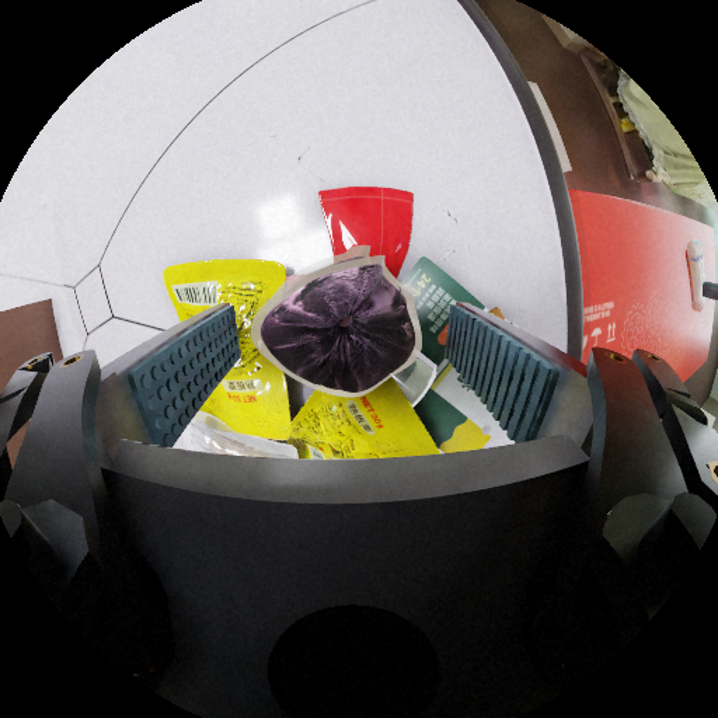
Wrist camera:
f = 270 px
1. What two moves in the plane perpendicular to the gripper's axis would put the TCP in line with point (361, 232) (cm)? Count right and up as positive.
[1.0, 3.9]
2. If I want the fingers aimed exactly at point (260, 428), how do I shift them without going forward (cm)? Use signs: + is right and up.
[-5.2, -6.9]
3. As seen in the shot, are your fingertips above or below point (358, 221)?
below
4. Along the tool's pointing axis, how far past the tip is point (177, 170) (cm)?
5.3
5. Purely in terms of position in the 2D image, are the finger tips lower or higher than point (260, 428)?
higher
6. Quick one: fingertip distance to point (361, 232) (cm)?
5.6
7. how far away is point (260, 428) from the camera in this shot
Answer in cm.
15.2
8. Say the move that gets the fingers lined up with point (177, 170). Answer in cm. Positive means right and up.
[-10.9, 9.7]
